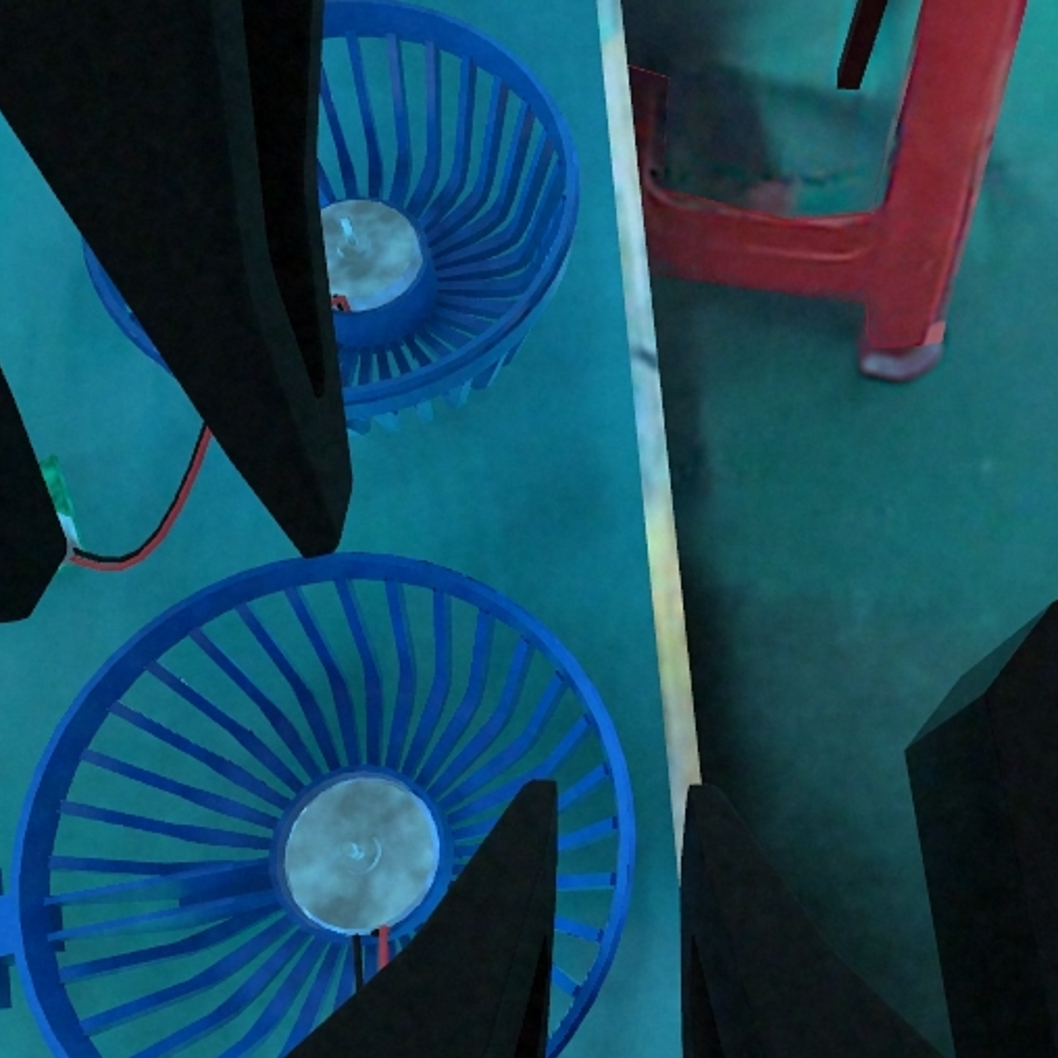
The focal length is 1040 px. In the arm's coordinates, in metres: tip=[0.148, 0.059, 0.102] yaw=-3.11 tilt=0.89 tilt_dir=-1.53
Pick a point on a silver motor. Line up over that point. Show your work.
Silver motor: pixel (344, 850)
Going straight down, the gripper lands at: (619, 858)
Gap right in the picture: about -0.041 m
Gap up in the picture: about 0.001 m
Picture right, in the arm's axes = (cos(yaw), sin(yaw)) = (cos(-3.11), sin(-3.11)) = (-1.000, -0.032)
Picture up, in the arm's axes = (-sin(yaw), cos(yaw)) = (0.032, -1.000)
Move = gap right * picture right + gap up * picture up = -0.041 * (-1.000, -0.032) + 0.001 * (0.032, -1.000) = (0.041, 0.000) m
Goal = tip + move = (0.148, 0.059) + (0.041, 0.000) = (0.189, 0.059) m
Length of the move = sqrt(0.041^2 + 0.000^2) = 0.041 m
Already lined up (within 0.02 m)? 0.041 >= 0.02, so no
